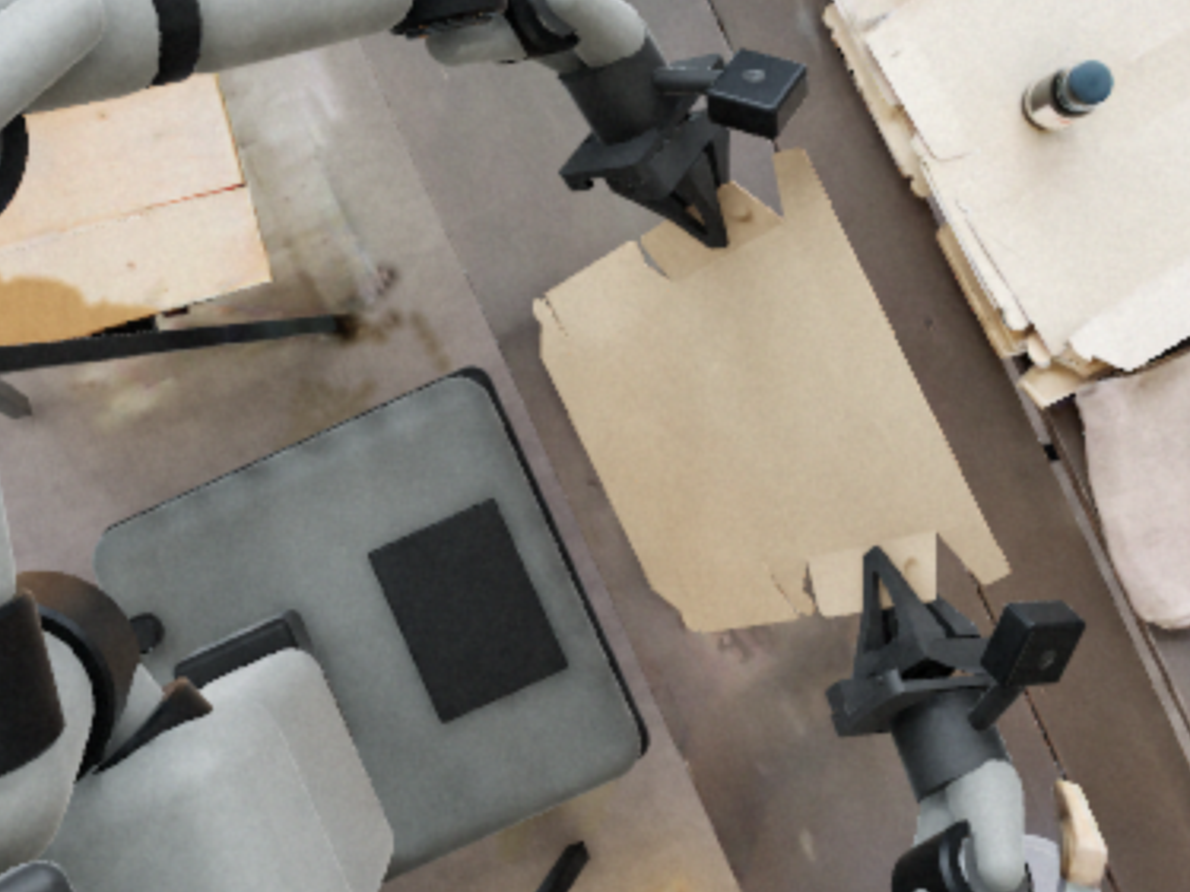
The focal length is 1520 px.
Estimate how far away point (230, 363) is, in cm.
183.3
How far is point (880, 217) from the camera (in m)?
1.164
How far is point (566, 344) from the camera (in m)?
1.114
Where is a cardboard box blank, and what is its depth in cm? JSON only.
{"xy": [775, 426], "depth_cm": 94.8}
